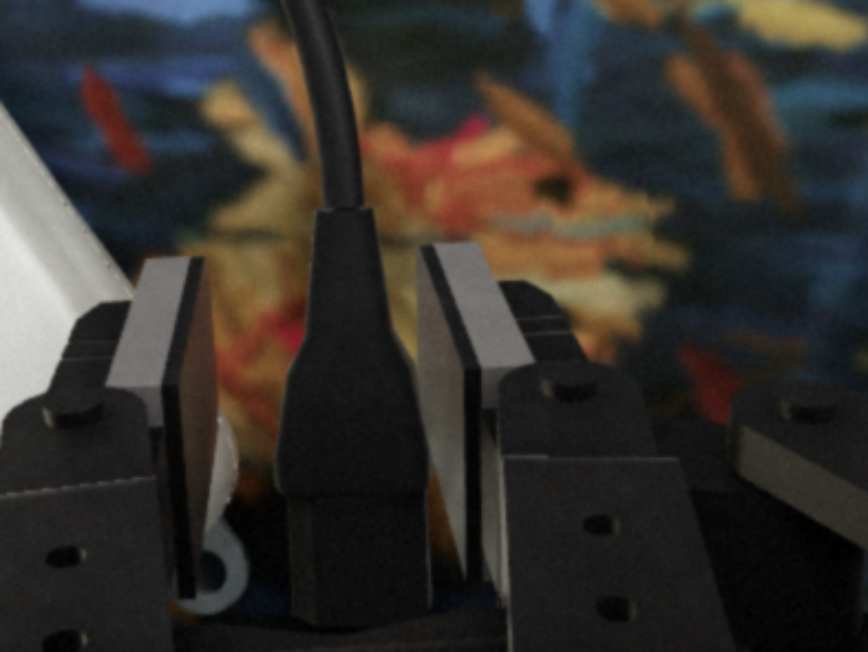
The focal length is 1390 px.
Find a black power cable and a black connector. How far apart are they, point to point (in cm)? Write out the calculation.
Black power cable: pixel (327, 69), depth ≈ 18.7 cm
Black connector: pixel (347, 460), depth ≈ 18.4 cm
Offset in the image plane ≈ 5.2 cm
Depth offset = 18.7 - 18.4 = 0.3 cm
Distance = sqrt(offset in the image plane^2 + depth offset^2) = sqrt(5.2^2 + 0.3^2) = 5.2 cm
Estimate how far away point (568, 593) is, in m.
0.081
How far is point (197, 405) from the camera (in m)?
0.140
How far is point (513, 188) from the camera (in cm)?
19.3
